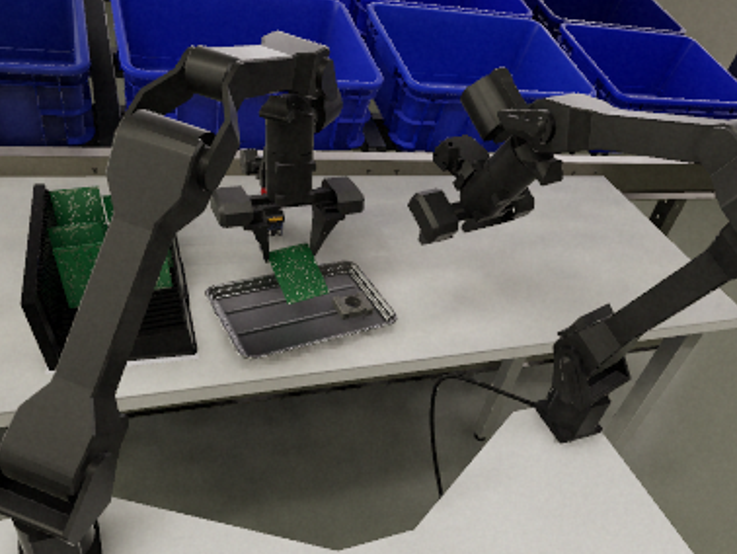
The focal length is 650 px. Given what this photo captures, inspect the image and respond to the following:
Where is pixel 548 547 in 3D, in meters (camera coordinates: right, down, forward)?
(0.193, 0.289, 0.664)

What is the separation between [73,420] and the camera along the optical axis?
514 mm

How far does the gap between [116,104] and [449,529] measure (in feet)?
3.039

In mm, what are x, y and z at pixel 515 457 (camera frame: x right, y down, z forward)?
(177, 217, 755)

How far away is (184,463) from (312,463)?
333 mm

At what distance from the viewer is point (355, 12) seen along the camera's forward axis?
1.423 metres

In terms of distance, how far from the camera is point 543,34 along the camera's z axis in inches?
57.84

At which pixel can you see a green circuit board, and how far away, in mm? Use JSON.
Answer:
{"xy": [305, 277], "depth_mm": 875}

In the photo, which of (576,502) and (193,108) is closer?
(576,502)

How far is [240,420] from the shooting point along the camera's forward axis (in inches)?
71.30

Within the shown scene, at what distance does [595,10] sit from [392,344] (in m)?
1.442

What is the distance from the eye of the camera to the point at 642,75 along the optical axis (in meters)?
1.694

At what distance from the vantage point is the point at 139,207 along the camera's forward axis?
53.1 centimetres

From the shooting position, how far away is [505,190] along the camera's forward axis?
2.539 feet

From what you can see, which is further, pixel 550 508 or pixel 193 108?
pixel 193 108

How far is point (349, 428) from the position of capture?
1.850 meters

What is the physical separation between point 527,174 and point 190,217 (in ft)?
1.269

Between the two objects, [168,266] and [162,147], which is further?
[168,266]
